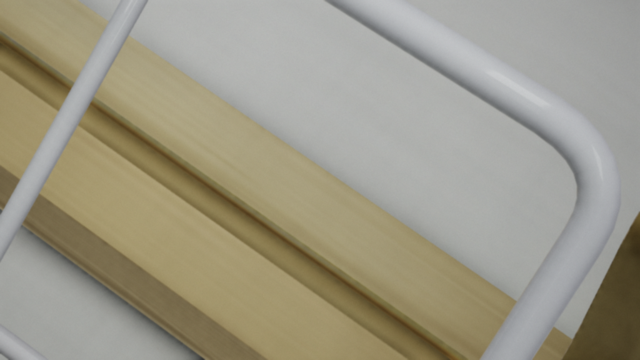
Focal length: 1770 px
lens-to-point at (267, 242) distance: 41.9 cm
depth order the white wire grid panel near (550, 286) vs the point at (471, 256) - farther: The point at (471, 256)
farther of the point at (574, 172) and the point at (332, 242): The point at (332, 242)
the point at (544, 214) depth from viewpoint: 45.1 cm
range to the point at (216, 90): 46.5 cm
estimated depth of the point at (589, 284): 44.2 cm
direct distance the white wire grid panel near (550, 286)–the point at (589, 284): 28.7 cm
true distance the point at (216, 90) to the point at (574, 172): 31.1 cm
